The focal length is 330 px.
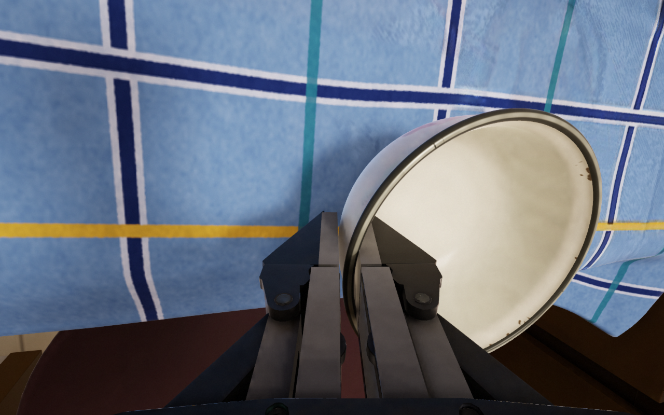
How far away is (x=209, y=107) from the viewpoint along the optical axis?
0.146 m

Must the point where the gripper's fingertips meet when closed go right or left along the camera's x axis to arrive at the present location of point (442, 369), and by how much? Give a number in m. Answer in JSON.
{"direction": "right", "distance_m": 0.018}

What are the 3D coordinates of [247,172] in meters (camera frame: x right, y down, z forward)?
(-0.041, -0.017, 0.157)

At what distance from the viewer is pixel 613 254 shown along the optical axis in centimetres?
26.3

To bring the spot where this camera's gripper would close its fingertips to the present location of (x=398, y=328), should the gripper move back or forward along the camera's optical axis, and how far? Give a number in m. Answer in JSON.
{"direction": "back", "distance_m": 0.060}

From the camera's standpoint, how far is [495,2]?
0.179 metres

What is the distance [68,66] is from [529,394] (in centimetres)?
18.1

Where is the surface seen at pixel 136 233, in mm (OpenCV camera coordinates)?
(-90, 12, 149)

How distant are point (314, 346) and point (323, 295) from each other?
0.016m

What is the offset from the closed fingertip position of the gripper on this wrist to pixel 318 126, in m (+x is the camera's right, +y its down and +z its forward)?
(-0.012, -0.055, 0.030)

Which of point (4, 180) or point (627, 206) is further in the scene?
point (627, 206)

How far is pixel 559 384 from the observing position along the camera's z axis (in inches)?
17.44

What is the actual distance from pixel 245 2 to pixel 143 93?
0.058 m

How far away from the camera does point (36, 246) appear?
5.48 inches

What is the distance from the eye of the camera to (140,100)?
13.7 cm

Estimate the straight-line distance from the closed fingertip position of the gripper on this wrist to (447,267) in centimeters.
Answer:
7.1

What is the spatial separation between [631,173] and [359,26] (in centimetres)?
23.7

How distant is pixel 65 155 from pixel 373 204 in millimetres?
130

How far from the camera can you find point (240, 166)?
156 millimetres

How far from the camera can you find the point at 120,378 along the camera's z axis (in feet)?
0.919

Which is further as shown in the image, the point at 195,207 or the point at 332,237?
the point at 195,207

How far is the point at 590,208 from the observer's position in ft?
0.418

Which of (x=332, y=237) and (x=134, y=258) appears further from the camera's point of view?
(x=134, y=258)

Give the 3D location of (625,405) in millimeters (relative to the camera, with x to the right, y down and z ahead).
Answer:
(339, 228, 376)

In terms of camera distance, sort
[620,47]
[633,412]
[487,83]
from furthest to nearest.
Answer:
[633,412] > [620,47] > [487,83]

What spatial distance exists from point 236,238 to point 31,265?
8.5 cm

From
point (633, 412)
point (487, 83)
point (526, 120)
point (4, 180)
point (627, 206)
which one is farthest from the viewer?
point (633, 412)
